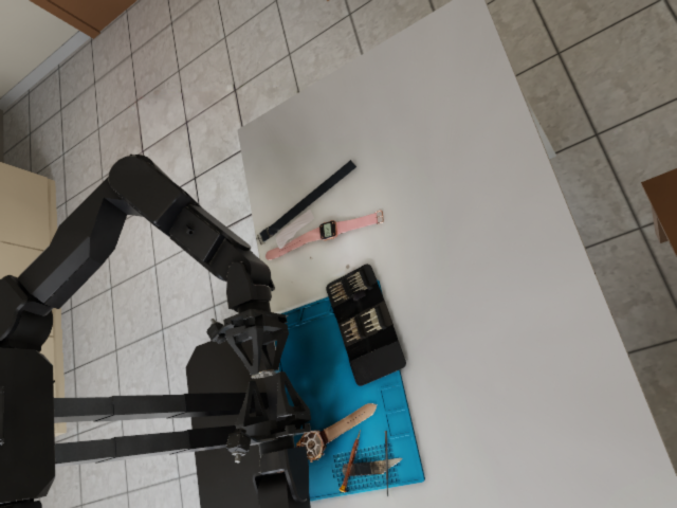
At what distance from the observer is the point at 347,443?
3.202 feet

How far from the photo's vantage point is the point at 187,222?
40.75 inches

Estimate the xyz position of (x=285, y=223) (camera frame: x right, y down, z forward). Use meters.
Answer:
(-0.112, -0.063, 1.150)

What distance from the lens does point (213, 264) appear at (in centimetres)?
100.8

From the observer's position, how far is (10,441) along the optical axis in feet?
3.102

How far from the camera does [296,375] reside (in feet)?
3.480

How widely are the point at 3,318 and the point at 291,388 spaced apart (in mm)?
556

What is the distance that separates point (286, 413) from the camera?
33.70 inches

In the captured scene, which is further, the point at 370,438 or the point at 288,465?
the point at 370,438

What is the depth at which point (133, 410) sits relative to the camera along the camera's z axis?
1329 mm

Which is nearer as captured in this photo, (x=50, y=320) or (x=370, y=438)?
(x=370, y=438)

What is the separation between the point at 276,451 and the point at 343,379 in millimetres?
199

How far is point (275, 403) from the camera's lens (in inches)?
68.77

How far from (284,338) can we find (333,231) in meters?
0.235

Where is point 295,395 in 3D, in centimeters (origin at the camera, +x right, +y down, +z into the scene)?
(-7.1, 23.3, 90.8)

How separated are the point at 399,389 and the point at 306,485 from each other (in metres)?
0.218

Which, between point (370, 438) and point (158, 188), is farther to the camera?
point (158, 188)
